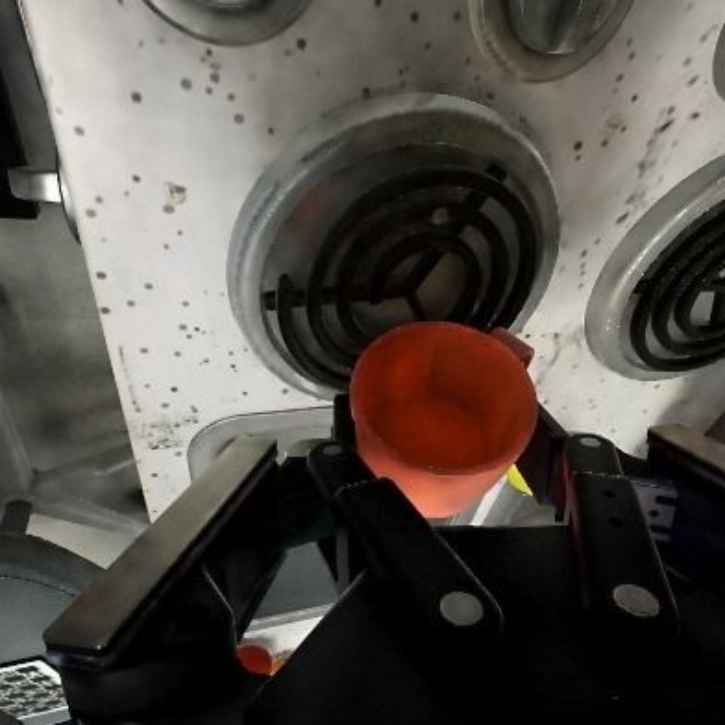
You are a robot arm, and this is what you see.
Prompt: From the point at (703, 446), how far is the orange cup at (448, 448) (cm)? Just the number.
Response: 8.1

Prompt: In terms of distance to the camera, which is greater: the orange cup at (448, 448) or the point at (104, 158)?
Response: orange cup at (448, 448)

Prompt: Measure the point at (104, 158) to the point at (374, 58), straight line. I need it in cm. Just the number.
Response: 8.5

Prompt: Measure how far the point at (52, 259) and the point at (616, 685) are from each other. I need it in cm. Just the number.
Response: 85.3

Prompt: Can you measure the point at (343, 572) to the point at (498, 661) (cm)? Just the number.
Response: 4.2

